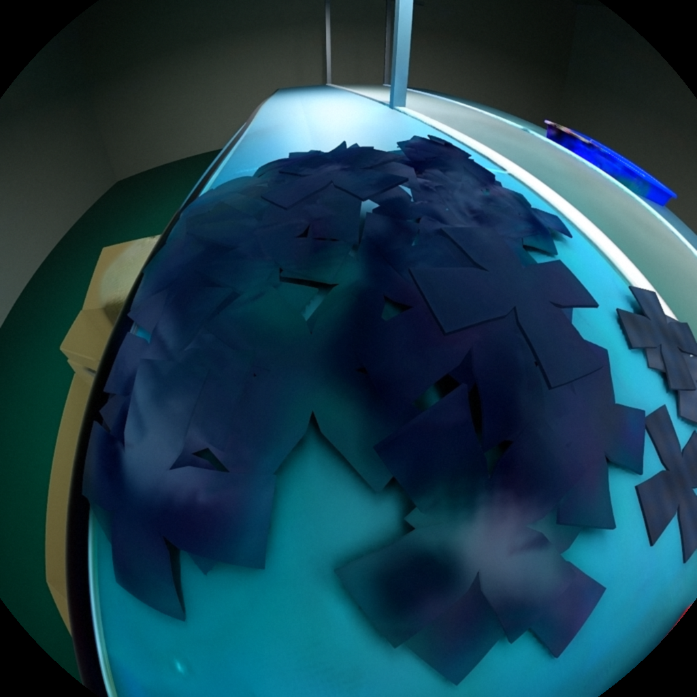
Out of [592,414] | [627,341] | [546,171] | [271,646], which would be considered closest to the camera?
[271,646]

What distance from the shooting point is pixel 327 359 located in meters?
0.116

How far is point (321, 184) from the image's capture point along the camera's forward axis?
165 mm

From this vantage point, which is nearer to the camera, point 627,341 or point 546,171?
point 627,341

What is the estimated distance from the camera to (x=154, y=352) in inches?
4.45

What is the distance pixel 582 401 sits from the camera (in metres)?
0.108

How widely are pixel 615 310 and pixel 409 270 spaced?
189 mm

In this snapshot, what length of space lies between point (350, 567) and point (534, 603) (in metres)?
0.071

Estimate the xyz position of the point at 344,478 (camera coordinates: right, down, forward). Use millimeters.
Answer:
(-1, 49, 105)

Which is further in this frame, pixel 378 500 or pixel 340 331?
pixel 340 331

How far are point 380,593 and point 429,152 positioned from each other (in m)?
0.335

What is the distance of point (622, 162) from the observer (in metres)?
0.453

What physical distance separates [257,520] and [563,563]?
0.115 meters

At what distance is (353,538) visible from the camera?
0.298 ft

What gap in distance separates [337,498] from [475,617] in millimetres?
71

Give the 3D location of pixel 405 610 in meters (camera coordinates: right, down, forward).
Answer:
(0.018, 0.084, 0.067)

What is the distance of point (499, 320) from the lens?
109 millimetres

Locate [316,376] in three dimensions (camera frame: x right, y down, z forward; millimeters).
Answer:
(-12, 11, 113)

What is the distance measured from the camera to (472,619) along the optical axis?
66mm

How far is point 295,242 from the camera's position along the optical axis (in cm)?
17.3

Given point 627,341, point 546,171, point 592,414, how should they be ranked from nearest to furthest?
point 592,414 → point 627,341 → point 546,171

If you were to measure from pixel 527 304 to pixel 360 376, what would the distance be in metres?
0.079

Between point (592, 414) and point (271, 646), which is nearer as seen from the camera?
point (271, 646)
